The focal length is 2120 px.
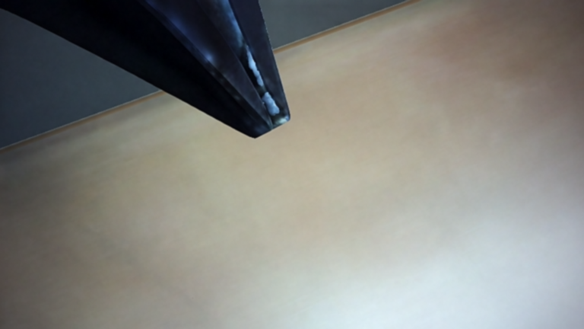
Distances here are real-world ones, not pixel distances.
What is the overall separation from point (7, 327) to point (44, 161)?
66 millimetres

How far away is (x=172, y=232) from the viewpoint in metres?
0.77

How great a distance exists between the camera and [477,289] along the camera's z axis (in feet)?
2.70

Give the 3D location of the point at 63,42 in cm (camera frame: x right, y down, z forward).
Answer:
(-18.3, -9.7, 168.9)

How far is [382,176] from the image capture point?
823 millimetres

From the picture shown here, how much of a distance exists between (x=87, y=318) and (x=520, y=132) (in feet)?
0.72

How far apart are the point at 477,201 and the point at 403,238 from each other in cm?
4.2

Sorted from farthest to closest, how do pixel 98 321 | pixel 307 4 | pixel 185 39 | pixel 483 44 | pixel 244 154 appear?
pixel 307 4 > pixel 483 44 > pixel 244 154 > pixel 98 321 > pixel 185 39

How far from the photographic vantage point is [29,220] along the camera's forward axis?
74.2 centimetres

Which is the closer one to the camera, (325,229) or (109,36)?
(109,36)

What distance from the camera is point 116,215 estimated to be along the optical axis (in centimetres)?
76.0

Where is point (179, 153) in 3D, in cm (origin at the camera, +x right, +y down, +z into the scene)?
(-4.2, -0.4, 78.3)

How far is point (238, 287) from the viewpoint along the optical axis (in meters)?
0.77

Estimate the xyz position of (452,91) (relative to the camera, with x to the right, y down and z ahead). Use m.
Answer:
(0.065, -0.030, 0.858)

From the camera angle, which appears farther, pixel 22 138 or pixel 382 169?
pixel 22 138

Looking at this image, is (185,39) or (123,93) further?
(123,93)

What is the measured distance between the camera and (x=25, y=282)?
73.1 cm

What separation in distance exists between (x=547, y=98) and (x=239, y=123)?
14.21 inches

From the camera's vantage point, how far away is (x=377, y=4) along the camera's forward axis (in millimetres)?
1860

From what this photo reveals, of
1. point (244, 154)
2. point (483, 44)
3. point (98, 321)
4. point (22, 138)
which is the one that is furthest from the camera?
point (22, 138)

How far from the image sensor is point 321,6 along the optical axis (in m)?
1.83

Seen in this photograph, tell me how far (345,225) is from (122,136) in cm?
9.4

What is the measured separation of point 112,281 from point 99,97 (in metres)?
0.94
